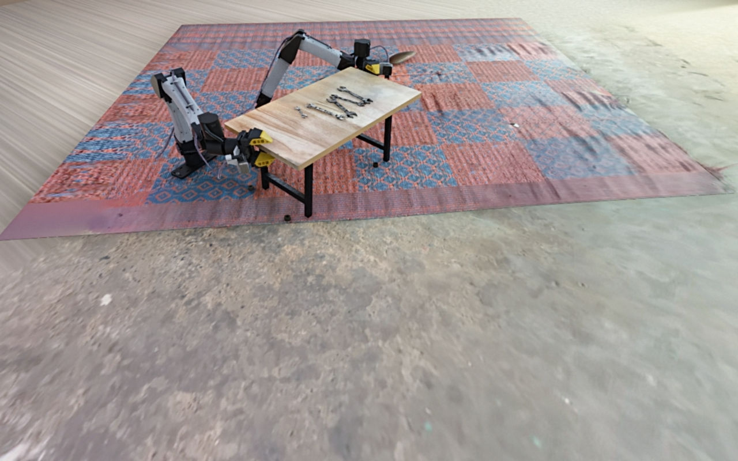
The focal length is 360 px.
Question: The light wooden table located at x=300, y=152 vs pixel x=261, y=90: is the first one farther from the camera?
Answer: No.

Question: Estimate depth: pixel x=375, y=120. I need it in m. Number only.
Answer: 1.26

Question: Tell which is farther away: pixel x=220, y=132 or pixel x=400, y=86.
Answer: pixel x=400, y=86

